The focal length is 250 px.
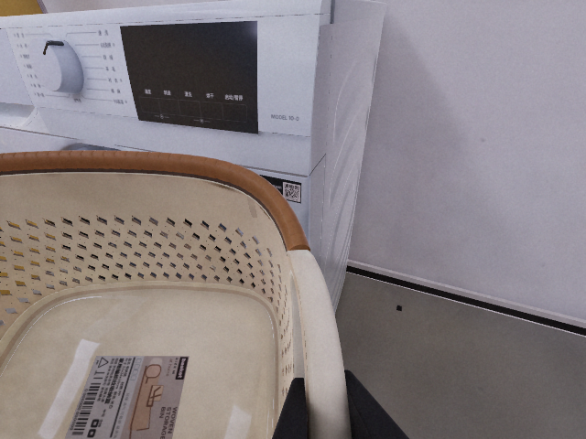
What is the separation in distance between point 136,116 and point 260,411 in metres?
0.32

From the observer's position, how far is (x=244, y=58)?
0.21 metres

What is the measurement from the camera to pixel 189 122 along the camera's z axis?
26.1 centimetres

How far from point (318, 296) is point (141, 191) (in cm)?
12.9

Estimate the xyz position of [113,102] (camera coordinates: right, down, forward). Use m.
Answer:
(-0.204, -0.133, 0.288)

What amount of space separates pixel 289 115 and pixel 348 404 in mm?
209

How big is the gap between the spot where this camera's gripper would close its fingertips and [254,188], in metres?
0.09

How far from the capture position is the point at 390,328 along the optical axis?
85.7 centimetres

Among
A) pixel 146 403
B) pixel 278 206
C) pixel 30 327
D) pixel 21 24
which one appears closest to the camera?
pixel 278 206

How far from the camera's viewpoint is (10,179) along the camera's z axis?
14.7cm

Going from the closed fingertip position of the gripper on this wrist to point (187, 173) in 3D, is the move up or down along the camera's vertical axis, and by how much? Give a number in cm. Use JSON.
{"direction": "up", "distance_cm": 7.7}

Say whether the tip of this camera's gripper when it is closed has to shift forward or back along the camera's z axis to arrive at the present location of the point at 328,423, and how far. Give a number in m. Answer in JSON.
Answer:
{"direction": "back", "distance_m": 0.017}

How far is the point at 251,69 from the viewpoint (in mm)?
216

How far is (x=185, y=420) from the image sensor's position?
18.8cm

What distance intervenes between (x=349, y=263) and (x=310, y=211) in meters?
0.78

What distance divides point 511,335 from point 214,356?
1.03 m

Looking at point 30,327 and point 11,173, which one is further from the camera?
point 30,327

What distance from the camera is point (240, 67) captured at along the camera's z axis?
0.717ft

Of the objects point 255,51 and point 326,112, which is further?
point 326,112

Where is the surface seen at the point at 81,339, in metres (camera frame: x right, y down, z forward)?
(-0.186, 0.105, 0.221)

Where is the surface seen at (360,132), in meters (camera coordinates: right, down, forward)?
(0.142, -0.185, 0.533)

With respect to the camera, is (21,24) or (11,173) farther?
(21,24)

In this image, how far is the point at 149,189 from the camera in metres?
0.15

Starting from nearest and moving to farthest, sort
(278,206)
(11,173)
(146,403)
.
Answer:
(278,206)
(11,173)
(146,403)

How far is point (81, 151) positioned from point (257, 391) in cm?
20.4

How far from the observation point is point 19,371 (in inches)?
8.33

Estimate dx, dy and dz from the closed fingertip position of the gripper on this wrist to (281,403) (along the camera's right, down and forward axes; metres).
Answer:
(-0.017, 0.084, 0.110)
